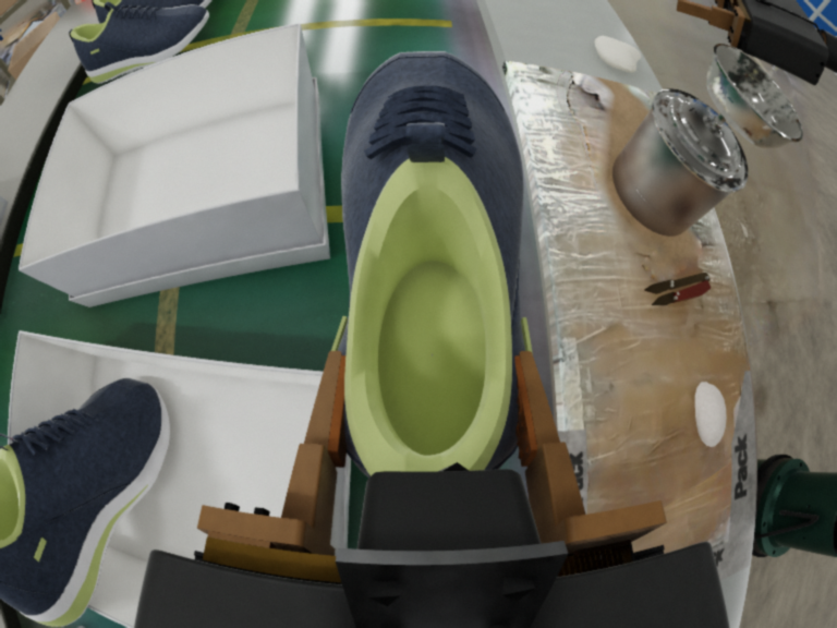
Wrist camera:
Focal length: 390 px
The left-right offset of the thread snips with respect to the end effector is 25 cm right.
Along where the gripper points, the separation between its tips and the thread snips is 18 cm.
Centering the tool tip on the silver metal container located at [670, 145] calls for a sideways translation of 22 cm right.
